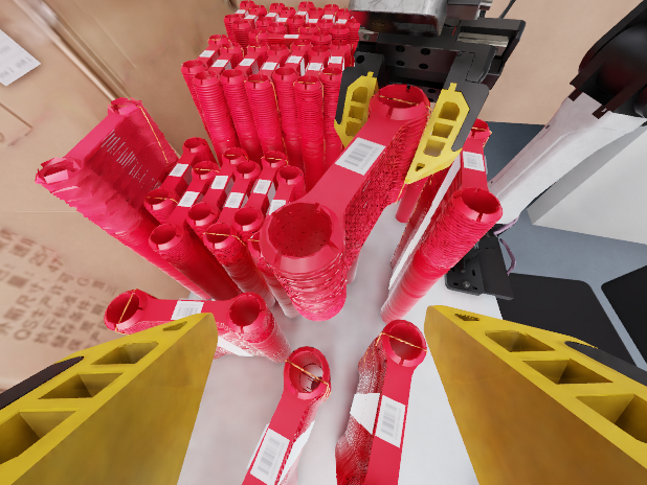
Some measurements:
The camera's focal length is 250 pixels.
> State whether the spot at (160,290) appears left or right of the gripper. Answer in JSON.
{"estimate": "left"}
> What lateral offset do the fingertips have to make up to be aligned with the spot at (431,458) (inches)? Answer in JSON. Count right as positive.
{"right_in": 6.5}
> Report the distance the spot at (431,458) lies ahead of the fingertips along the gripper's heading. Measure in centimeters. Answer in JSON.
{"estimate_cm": 11.6}
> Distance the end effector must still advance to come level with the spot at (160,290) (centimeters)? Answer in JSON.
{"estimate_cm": 28.1}
